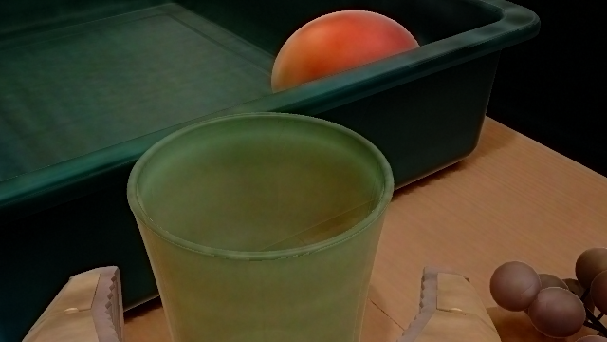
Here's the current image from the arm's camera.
lateral move to align with the green cup @ (240, 198): left 11mm
offset from gripper axis to the surface at (504, 0): right 101mm, up 75mm
end effector advance needed to reach the green cup @ (240, 198): 23mm
forward reach from the gripper tips to the surface at (504, 0): 147mm
Gripper-view vertical move to the green cup @ (240, 198): up
left/right shift for the surface at (498, 190): right 100mm
the surface at (574, 253) horizontal side vs hand: right
